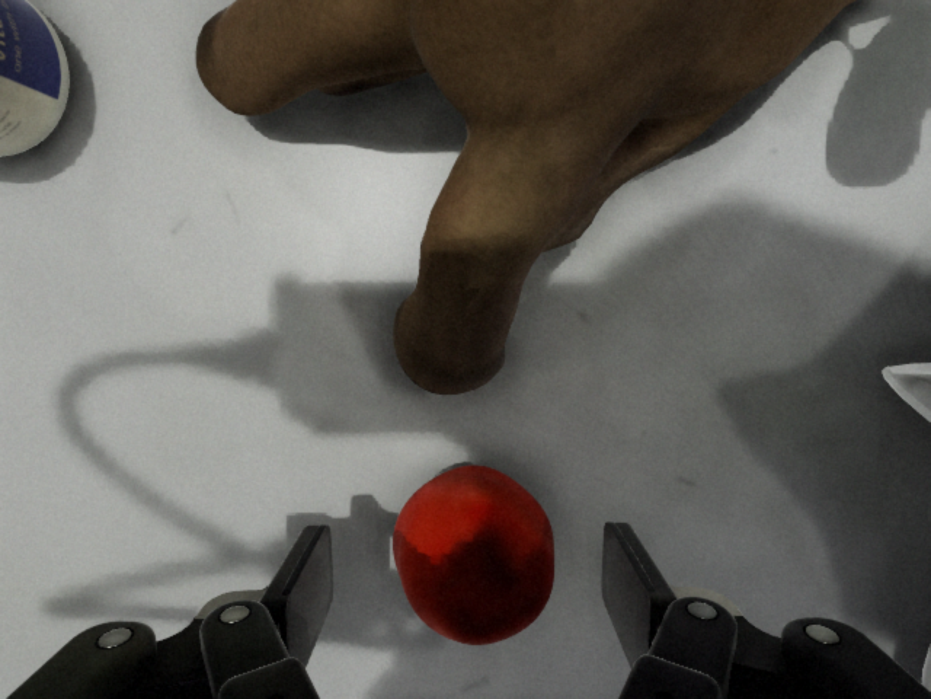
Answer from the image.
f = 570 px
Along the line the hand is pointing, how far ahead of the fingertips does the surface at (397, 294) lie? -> 2.7 cm or so.
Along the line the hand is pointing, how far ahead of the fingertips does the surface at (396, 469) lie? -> 2.5 cm or so.
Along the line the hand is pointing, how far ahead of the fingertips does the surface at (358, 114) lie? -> 2.8 cm or so.
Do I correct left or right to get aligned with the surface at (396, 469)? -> Easy: left.
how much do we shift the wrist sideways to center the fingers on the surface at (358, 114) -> 3.2 cm left, roughly.
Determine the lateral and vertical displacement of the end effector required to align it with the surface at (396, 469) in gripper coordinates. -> The gripper should go 2.3 cm left and 1.1 cm up.
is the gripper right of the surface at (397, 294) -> yep
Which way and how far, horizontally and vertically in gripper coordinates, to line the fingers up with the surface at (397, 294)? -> The in-plane displacement from the gripper axis to the surface at (397, 294) amounts to 2.1 cm left and 6.6 cm up.
